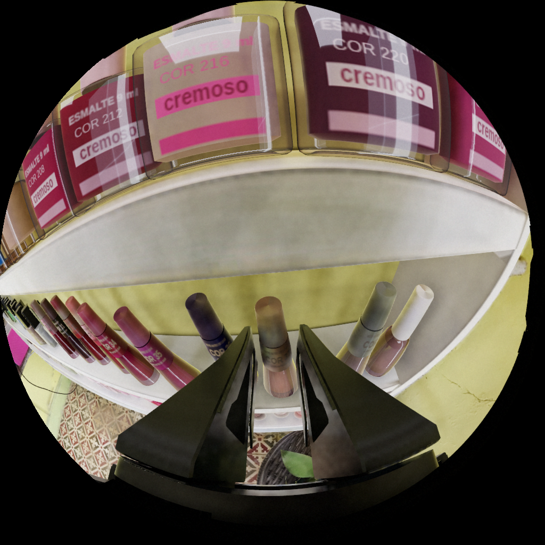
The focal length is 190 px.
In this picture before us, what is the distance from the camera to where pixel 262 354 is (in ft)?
0.29

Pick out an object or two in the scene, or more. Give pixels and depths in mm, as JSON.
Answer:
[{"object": "tall purple bottle", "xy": [220, 342], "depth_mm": 87}, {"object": "tall grey bottle", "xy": [368, 321], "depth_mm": 78}, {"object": "nude bottle", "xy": [189, 113], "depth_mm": 26}, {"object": "tall peach bottle", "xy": [269, 313], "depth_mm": 67}]

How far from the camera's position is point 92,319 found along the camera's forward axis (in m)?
0.08

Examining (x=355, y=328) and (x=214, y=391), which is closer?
(x=214, y=391)

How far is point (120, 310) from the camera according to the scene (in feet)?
0.24

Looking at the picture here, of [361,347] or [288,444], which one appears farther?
[288,444]

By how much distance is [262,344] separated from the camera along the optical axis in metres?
0.08

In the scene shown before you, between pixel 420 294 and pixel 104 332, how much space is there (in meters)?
0.19

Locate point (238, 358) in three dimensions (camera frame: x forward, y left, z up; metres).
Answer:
(0.064, 0.013, -0.032)

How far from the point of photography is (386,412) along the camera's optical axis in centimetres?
3.0

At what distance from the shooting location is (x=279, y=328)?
7.2cm

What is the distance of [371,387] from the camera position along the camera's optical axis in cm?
4.1

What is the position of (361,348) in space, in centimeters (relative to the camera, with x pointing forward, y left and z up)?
(8.7, -4.8, -4.1)

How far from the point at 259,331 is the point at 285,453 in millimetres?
385

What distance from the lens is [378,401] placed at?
0.04m

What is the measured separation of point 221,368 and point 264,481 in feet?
2.49

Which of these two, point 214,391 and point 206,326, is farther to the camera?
point 206,326

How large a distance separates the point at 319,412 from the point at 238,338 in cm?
5.2
